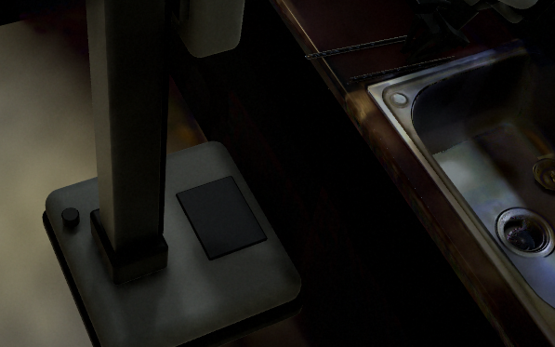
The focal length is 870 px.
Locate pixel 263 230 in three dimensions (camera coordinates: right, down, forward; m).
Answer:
(-0.033, 0.133, 2.039)

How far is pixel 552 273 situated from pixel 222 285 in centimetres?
72.0

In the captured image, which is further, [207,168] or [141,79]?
[207,168]

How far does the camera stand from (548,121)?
5.647 ft

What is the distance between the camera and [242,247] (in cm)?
199.6

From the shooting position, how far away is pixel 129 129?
1545 mm

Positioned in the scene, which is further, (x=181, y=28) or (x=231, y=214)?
(x=231, y=214)

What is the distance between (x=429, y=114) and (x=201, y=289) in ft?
2.122

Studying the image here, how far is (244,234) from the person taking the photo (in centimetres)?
201.6

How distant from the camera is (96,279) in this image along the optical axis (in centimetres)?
190.5

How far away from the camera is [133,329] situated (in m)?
1.845

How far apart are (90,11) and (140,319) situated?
29.34 inches

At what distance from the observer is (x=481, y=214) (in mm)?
1631

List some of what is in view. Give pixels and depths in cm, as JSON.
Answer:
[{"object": "black straw", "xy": [361, 78], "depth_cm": 154.4}, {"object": "sink strainer plug", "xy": [549, 179], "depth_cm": 169.7}]

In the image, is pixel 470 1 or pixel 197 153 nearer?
pixel 470 1

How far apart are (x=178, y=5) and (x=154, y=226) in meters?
0.621

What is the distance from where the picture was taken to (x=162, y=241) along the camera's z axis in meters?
1.886

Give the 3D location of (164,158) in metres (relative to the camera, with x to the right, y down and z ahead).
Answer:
(-0.220, -0.029, 1.680)
